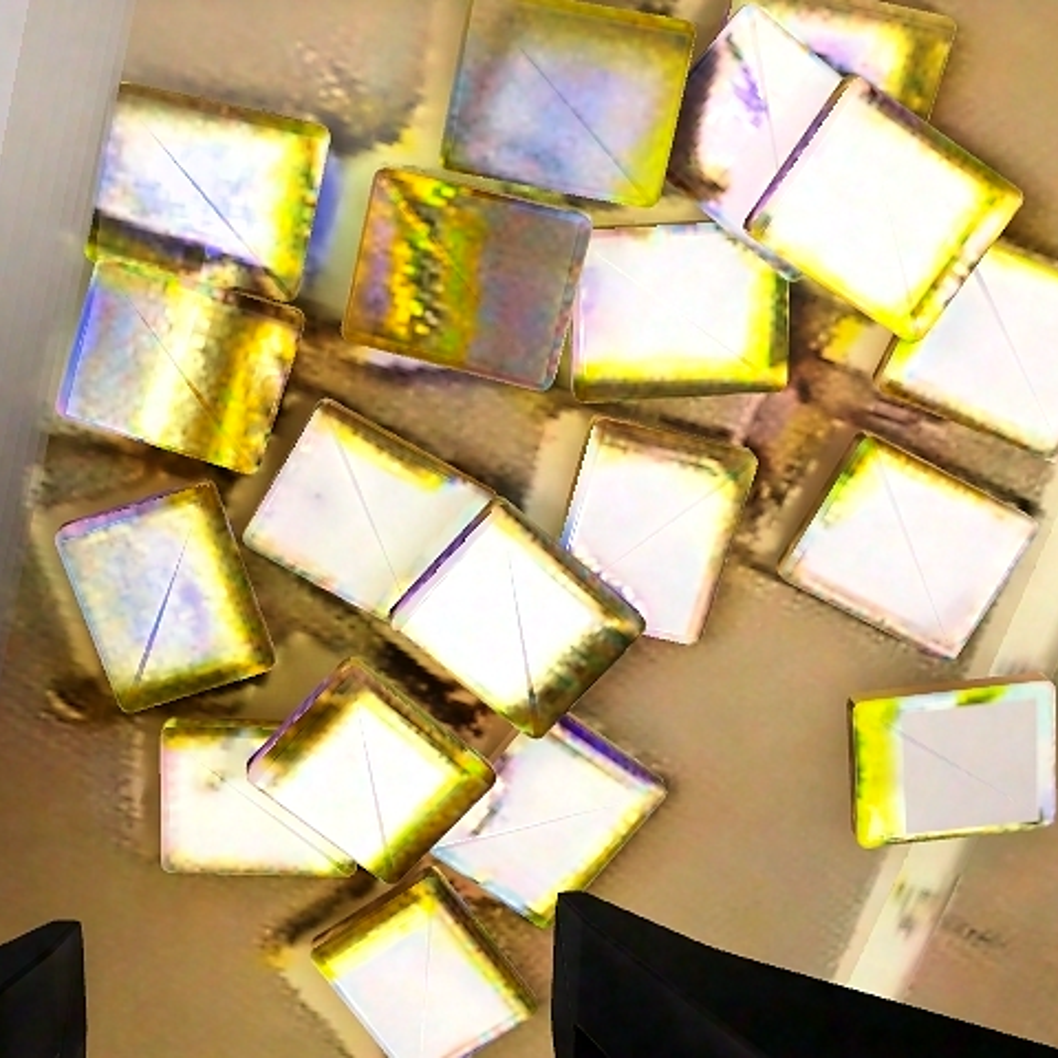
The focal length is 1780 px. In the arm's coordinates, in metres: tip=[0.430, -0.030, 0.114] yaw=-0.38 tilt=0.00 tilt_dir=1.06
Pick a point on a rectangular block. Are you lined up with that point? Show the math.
Rectangular block: pixel (995, 781)
Going straight down, the gripper lands at: (323, 576)
Gap right in the picture ≈ 0.109 m
Gap up in the picture ≈ -0.035 m
Picture right, in the arm's axes = (cos(yaw), sin(yaw)) = (cos(-0.38), sin(-0.38)) = (0.929, -0.371)
Picture up, in the arm's axes = (-sin(yaw), cos(yaw)) = (0.371, 0.929)
Move = gap right · picture right + gap up · picture up = 0.109 · (0.929, -0.371) + (-0.035) · (0.371, 0.929) = (0.088, -0.073) m
Target = tip + move = (0.430, -0.030) + (0.088, -0.073) = (0.518, -0.103) m
Length of the move = √(0.088² + (-0.073)²) = 0.114 m
Lined up (within 0.02 m)? 0.114 ≥ 0.02, so no
